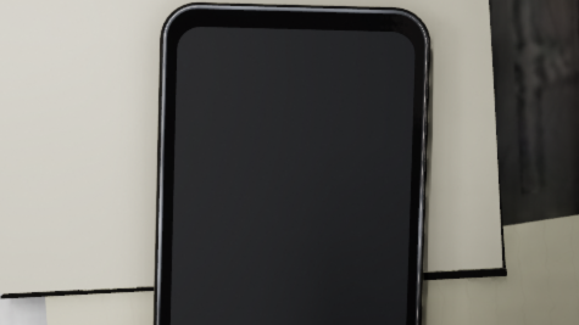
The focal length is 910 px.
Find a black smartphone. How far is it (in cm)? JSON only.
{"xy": [301, 324], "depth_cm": 26.2}
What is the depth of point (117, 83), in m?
0.269
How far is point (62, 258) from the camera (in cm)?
27.1
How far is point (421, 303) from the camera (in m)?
0.262
